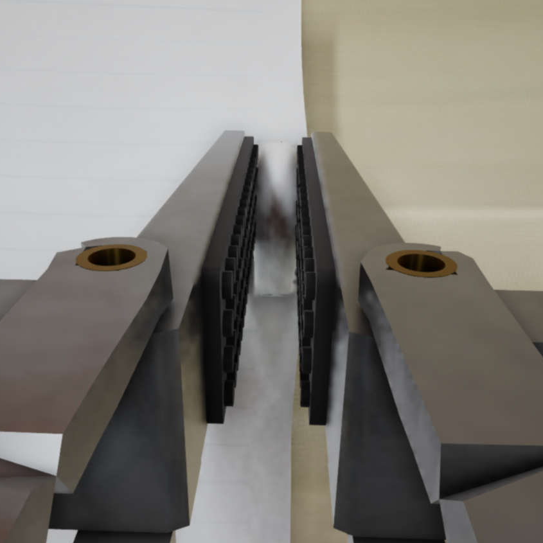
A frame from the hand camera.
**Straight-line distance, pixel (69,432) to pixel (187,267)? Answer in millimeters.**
32 mm

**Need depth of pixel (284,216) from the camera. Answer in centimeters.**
12.4 cm

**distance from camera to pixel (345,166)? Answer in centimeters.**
10.2 cm

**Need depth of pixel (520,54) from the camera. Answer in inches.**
7.6 in

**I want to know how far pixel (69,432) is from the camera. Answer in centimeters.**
3.1 cm

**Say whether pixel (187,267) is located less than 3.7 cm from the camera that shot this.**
No

